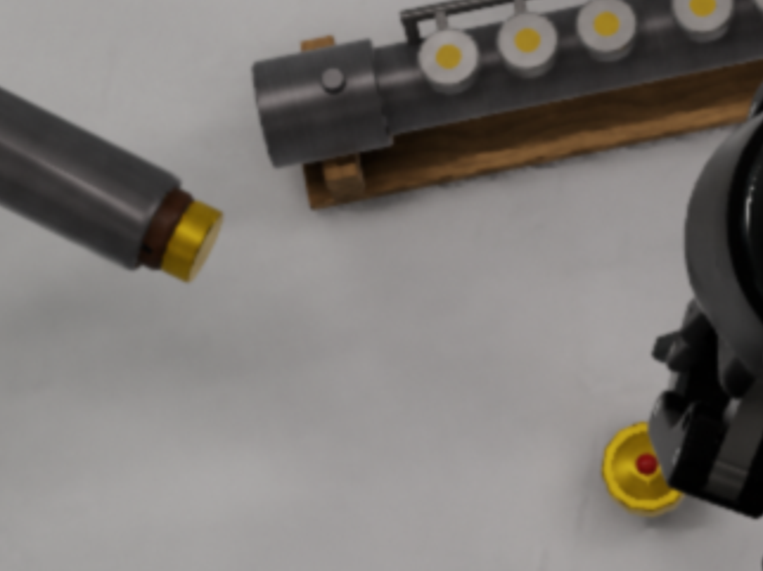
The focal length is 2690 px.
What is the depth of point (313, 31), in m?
1.003
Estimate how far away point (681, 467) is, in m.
0.699
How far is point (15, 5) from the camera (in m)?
1.016
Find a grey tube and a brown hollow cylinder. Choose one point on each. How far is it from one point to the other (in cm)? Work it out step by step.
Grey tube: pixel (95, 202), depth ~ 78.9 cm
Brown hollow cylinder: pixel (169, 223), depth ~ 79.1 cm
Offset in the image plane ~ 2.2 cm
Depth offset = 79.1 - 78.9 = 0.2 cm
Total distance = sqrt(offset in the image plane**2 + depth offset**2) = sqrt(2.2**2 + 0.2**2) = 2.2 cm
